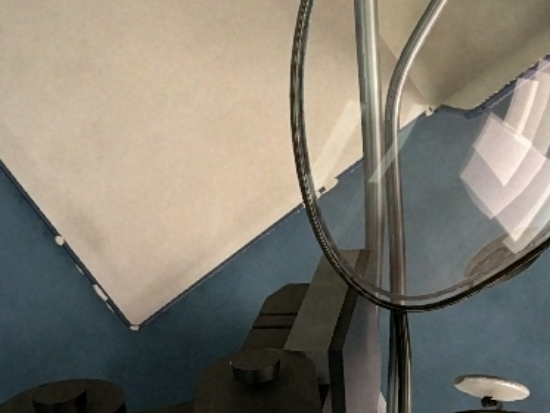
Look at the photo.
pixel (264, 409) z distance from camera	109 millimeters.
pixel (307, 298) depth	138 millimeters.
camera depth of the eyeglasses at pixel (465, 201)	136 millimeters.
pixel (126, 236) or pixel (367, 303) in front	Pixel (367, 303).
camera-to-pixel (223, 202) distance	265 millimeters.
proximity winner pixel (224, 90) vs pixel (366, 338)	Pixel (366, 338).
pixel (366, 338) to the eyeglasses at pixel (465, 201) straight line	23 millimeters.
